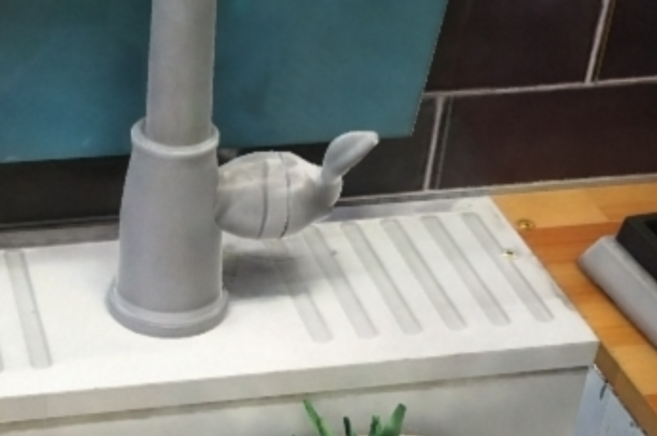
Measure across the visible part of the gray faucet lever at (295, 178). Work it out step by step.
Actual size ≈ 2.9 cm
Endpoints: (290, 152), (306, 227)
Size in the image = √((306 − 290)² + (227 − 152)²) = 77 px
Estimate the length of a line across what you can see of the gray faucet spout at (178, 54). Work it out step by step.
Actual size ≈ 2.2 cm
Endpoints: (150, 53), (214, 56)
Size in the image = √((214 − 150)² + (56 − 53)²) = 64 px
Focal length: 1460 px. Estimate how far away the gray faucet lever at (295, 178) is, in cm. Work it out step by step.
Distance = focal length × actual size / size in the image = 1460 × 2.9 / 77 = 55.0 cm
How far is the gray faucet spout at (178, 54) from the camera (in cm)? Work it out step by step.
Distance = focal length × actual size / size in the image = 1460 × 2.2 / 64 = 50.2 cm
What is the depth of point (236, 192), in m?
0.543
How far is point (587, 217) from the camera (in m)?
0.645
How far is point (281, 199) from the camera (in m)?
0.543
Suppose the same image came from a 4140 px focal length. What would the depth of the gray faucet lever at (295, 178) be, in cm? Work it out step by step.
Distance = focal length × actual size / size in the image = 4140 × 2.9 / 77 = 155.9 cm
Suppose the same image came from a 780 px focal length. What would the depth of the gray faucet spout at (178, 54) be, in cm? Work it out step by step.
Distance = focal length × actual size / size in the image = 780 × 2.2 / 64 = 26.8 cm
